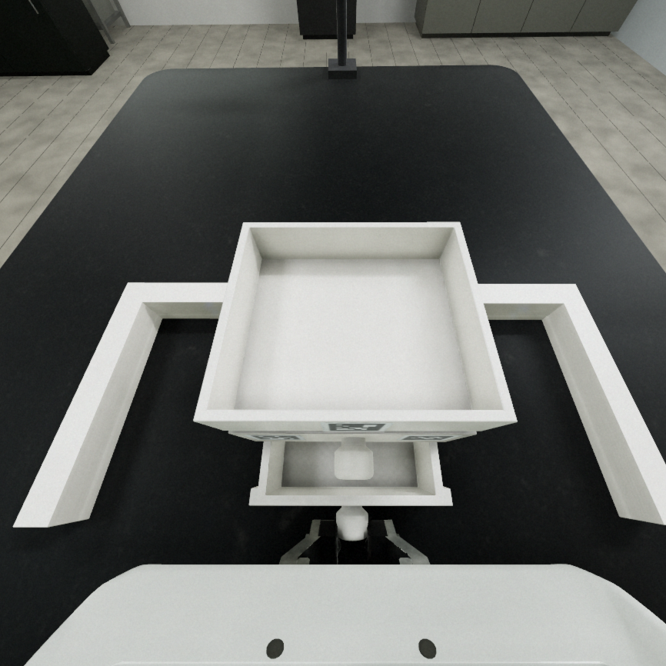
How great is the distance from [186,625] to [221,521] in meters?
0.100

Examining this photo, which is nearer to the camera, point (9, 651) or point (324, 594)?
point (324, 594)

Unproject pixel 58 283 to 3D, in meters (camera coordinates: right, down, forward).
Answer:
(-0.271, -0.051, 0.280)

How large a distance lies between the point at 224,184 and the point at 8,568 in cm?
37.5

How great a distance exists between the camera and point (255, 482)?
0.639ft

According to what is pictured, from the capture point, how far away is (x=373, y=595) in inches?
4.01

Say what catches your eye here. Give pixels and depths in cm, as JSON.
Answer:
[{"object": "white drawer cabinet", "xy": [359, 318], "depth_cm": 13.8}]

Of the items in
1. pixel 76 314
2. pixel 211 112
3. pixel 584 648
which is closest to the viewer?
pixel 584 648

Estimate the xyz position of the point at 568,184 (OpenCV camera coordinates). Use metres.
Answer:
(0.298, -0.187, 0.318)

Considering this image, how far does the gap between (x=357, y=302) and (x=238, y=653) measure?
0.131m

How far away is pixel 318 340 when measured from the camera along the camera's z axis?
0.134 metres

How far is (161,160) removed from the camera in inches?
14.45

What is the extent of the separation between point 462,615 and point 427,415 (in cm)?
6.7

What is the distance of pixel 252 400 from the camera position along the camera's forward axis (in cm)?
12.3

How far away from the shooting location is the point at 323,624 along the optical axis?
9.2 cm

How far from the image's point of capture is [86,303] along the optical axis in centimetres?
26.8

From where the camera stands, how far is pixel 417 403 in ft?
0.389

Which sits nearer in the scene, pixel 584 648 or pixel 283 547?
pixel 584 648
